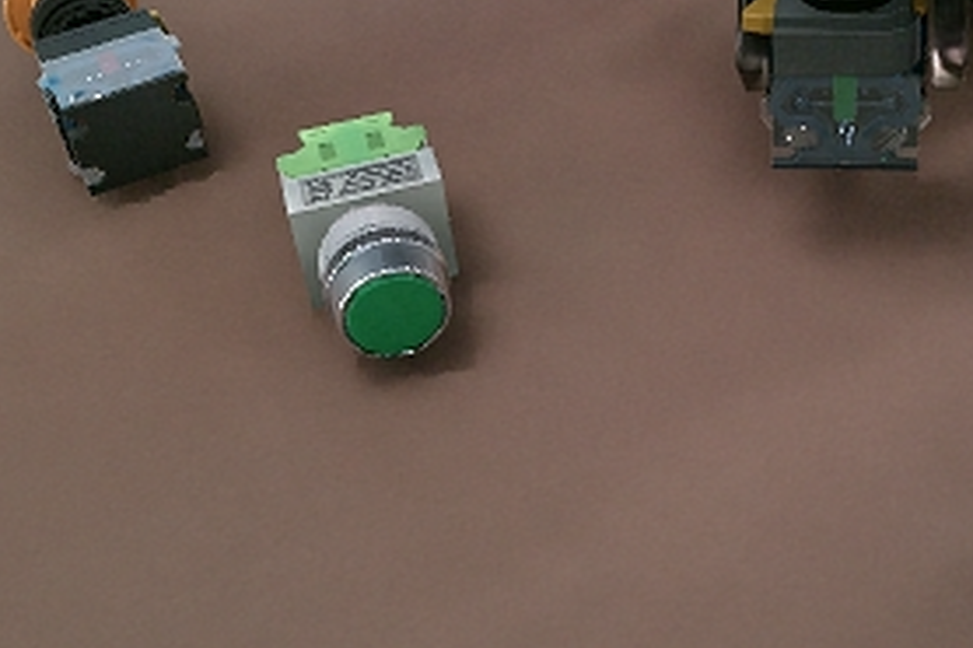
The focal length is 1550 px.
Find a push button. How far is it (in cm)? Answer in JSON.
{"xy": [348, 260], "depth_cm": 34.5}
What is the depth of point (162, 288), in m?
0.387
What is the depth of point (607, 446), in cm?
33.0
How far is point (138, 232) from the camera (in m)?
0.407
